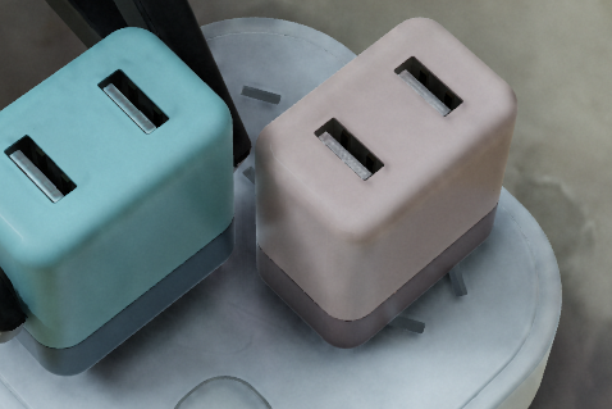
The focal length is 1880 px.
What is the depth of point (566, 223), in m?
0.387
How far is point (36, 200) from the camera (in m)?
0.280
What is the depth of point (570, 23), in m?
0.412
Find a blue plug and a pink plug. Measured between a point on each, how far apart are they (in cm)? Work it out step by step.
Blue plug: at (153, 149), depth ≈ 28.6 cm
Pink plug: at (382, 204), depth ≈ 29.8 cm
Offset across the image ≈ 3.5 cm
Depth offset = 29.8 - 28.6 = 1.2 cm
Distance = √(offset across the image² + depth offset²) = √(3.5² + 1.2²) = 3.7 cm
